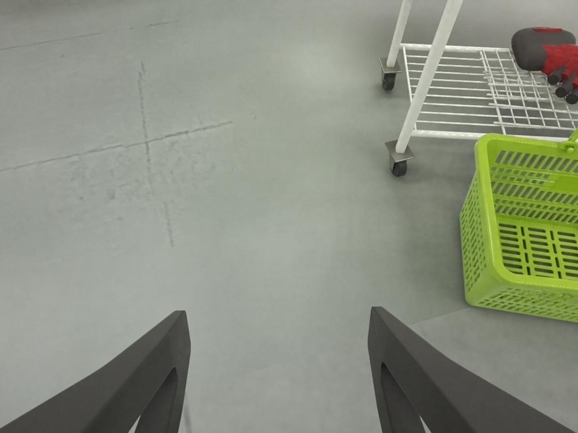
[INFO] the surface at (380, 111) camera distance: 92.1 cm
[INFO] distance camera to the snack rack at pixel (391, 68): 90.9 cm
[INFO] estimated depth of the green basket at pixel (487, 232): 55.2 cm
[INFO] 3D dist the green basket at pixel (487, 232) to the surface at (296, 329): 32.4 cm
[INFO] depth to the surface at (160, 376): 8.7 cm
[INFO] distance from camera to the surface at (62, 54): 101.0 cm
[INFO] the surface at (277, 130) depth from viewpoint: 88.9 cm
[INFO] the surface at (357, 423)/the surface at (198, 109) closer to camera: The surface at (357, 423)
